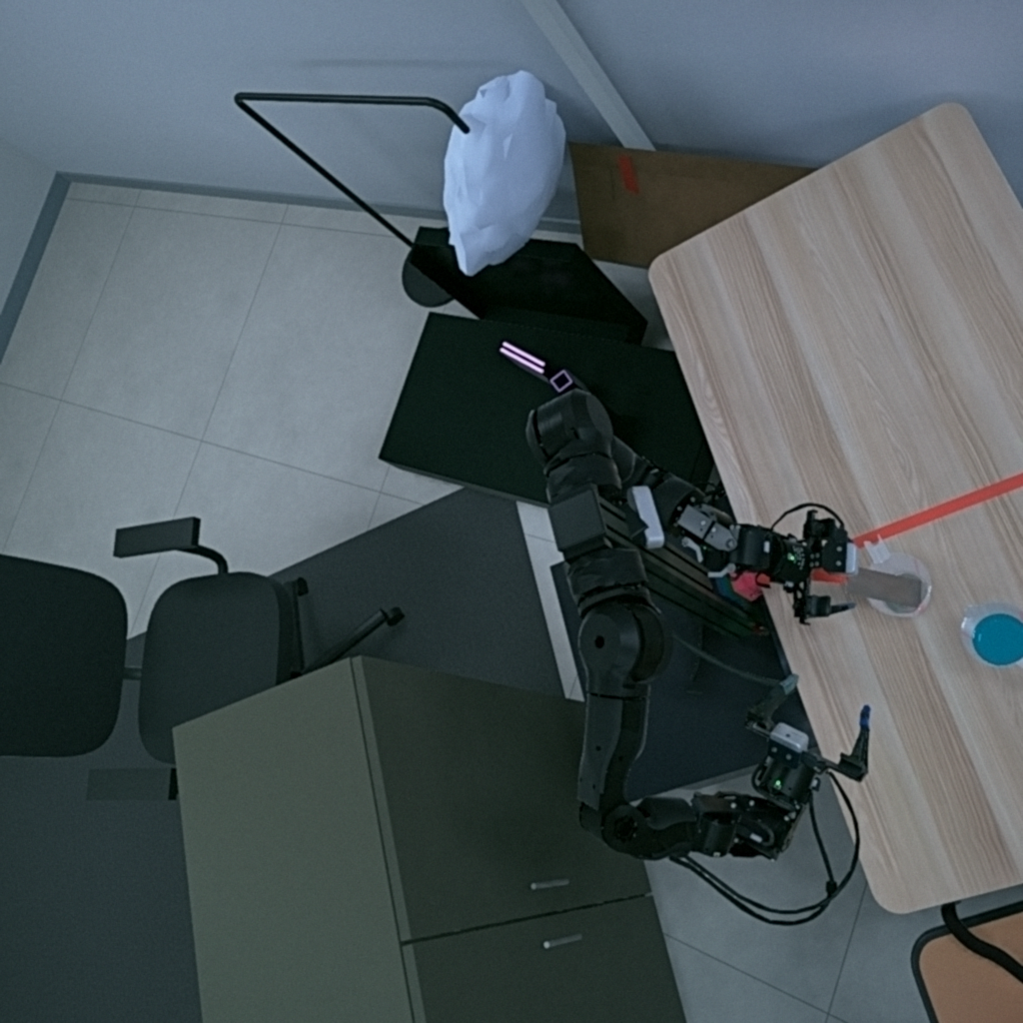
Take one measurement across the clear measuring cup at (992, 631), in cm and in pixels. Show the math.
Physical size ≈ 9.3 cm
Edges: (992, 600), (992, 667)
Apparent size = 667 - 600 = 67 px
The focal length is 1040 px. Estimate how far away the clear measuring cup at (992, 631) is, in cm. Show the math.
Depth = focal length * physical size / apparent size = 1040 * 9.3 / 67 = 144.4 cm
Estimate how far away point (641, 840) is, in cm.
126.3
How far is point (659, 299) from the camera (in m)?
1.95
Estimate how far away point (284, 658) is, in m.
2.55
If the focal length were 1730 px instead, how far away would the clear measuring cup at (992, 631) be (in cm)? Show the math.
Depth = focal length * physical size / apparent size = 1730 * 9.3 / 67 = 240.1 cm
